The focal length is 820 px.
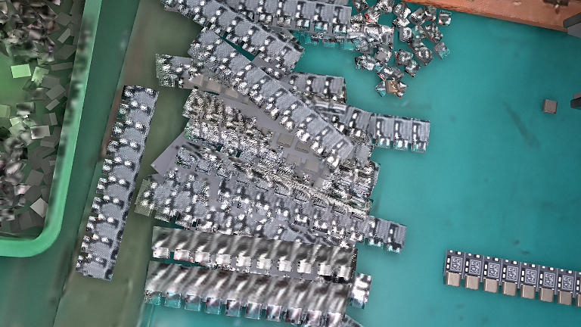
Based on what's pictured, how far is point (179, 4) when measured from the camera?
472mm

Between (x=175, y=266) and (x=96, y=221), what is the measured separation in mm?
50

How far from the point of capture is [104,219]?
445 mm

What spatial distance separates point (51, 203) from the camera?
0.425 meters

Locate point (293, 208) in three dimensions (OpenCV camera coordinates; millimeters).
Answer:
(1, 25, 451)

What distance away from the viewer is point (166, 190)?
441 millimetres

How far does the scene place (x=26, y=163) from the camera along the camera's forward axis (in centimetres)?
45.4

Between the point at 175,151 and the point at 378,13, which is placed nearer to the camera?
the point at 175,151

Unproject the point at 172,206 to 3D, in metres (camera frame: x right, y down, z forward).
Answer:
(-0.064, 0.023, 0.441)

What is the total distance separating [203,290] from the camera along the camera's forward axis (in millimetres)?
438

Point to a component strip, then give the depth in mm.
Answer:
[411, 127], 473 mm

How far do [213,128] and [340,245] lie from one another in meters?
0.095

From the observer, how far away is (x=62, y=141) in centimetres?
43.3

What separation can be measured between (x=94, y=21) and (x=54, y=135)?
0.219 feet

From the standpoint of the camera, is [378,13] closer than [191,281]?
No

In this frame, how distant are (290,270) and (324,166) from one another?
6.0cm

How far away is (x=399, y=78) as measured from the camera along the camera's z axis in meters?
0.479
